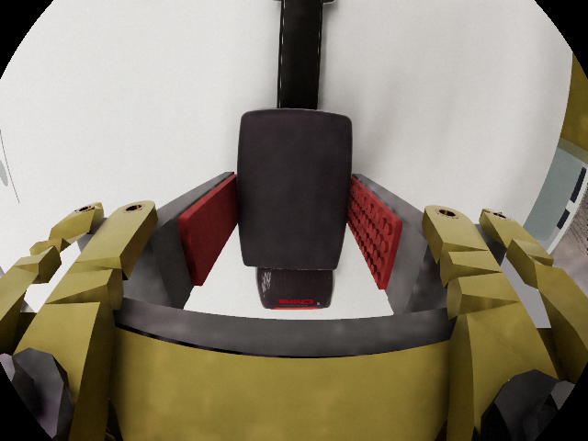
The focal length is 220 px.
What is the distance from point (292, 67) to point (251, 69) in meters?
0.03

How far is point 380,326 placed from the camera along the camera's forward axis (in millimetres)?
22

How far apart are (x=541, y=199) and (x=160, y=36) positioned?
96.2cm

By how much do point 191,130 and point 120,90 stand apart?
2.27 inches

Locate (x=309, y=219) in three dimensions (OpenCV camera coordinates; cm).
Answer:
(0.6, -0.1, 9.4)

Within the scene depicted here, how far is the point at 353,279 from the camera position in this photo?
170 millimetres

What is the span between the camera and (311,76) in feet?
0.27

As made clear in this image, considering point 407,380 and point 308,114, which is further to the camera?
point 308,114

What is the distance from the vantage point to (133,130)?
4.13 inches

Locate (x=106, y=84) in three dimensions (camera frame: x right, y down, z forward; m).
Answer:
(-0.116, -0.084, 0.086)

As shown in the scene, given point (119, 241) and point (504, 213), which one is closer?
point (119, 241)

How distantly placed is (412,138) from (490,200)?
0.09 metres

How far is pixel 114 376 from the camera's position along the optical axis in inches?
0.49

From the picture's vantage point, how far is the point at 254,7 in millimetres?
72

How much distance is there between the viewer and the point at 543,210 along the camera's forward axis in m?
0.44

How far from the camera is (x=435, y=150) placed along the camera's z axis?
11.1 cm

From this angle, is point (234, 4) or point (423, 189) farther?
point (423, 189)
